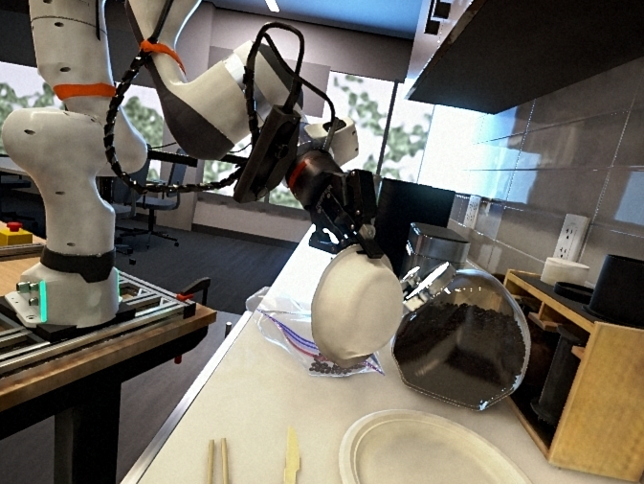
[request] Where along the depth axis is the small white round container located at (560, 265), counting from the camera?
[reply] 624 mm
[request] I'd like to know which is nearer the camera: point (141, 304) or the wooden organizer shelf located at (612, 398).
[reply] the wooden organizer shelf located at (612, 398)
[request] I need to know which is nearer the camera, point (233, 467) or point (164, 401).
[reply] point (233, 467)
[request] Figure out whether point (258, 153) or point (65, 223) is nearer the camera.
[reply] point (258, 153)
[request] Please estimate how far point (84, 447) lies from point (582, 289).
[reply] 975 mm
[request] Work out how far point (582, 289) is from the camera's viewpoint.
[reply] 602 mm
